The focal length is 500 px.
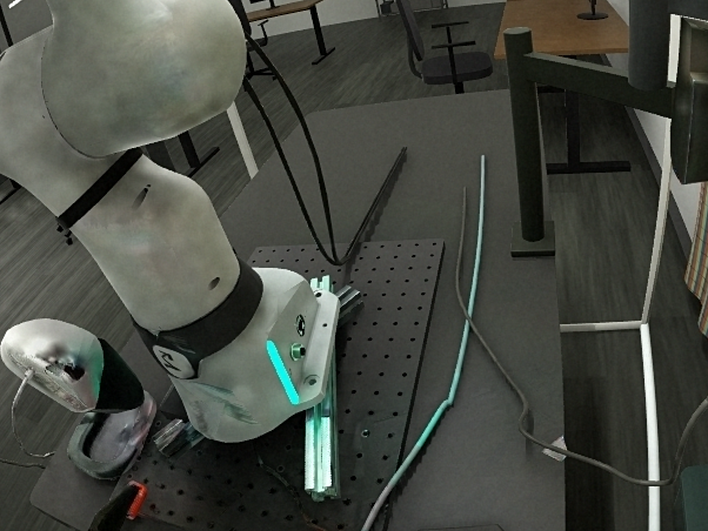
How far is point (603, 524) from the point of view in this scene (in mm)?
1151

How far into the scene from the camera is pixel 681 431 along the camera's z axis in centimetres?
126.9

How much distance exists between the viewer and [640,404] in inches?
55.06

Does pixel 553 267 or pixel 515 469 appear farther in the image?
pixel 553 267

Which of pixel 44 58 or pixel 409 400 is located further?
pixel 409 400

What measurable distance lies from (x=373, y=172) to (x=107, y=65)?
0.701 m

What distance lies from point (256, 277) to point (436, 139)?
635 millimetres

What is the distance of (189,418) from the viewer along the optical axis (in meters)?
0.493

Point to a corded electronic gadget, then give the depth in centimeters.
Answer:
[48,348], 40.4 centimeters

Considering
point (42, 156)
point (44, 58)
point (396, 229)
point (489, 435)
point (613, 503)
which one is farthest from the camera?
point (613, 503)

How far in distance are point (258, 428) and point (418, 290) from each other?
0.267 m

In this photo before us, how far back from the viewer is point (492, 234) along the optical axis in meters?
0.692

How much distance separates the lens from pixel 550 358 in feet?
1.632

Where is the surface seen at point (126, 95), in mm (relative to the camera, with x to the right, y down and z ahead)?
(-141, -97, 273)

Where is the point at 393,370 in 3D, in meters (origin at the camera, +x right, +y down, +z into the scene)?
(0.040, 0.113, 0.533)

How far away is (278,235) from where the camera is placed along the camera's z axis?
2.758ft

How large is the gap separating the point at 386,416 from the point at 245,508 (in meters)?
0.168

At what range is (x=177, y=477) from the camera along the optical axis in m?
0.486
